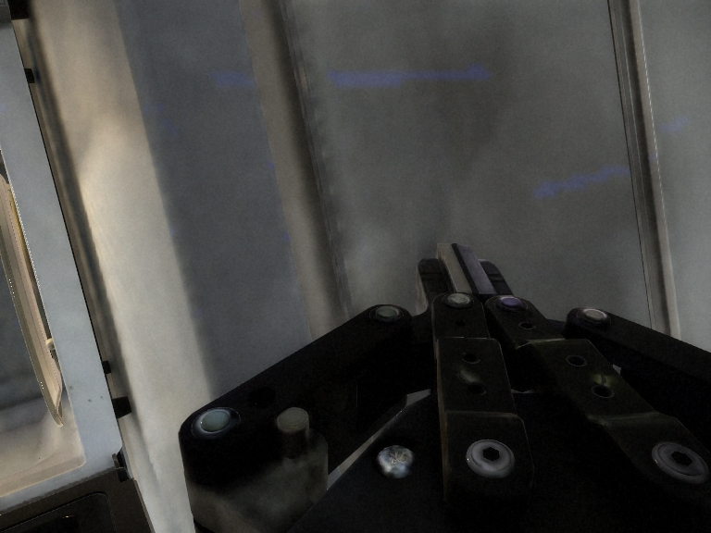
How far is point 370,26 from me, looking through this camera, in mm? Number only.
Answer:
174
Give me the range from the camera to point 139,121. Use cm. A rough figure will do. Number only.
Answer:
14
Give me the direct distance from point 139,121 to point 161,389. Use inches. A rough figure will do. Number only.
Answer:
6
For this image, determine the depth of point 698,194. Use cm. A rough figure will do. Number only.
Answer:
29
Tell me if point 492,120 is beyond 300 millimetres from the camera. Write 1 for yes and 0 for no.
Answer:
0
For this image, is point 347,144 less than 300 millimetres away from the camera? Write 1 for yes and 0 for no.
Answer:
1
